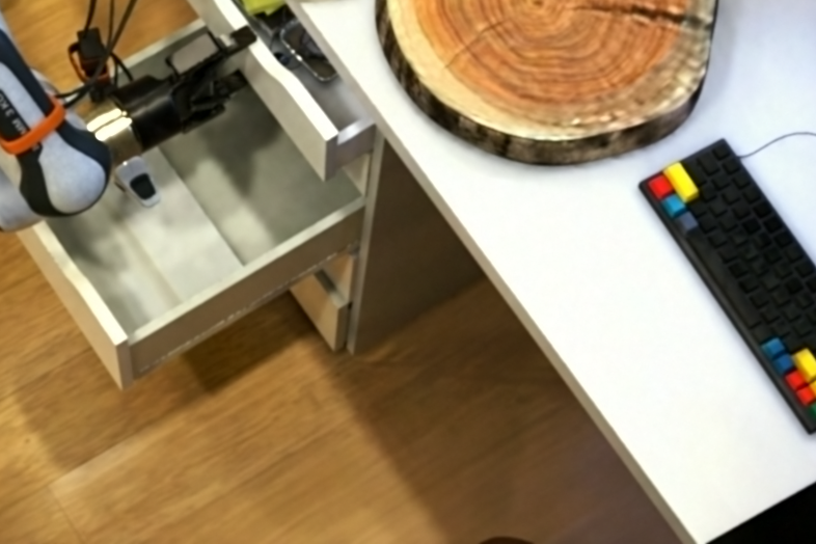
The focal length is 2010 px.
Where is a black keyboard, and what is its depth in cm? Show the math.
Pixel: (795, 353)
Endpoints: (724, 312), (807, 255)
Size in pixels = √((807 − 724)² + (312 − 255)²) = 101 px
Actual size ≈ 10.6 cm
Depth = focal length × actual size / size in pixels = 2010 × 10.6 / 101 = 211.0 cm
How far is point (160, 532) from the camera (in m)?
2.640
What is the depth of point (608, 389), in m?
1.964
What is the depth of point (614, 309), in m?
1.997
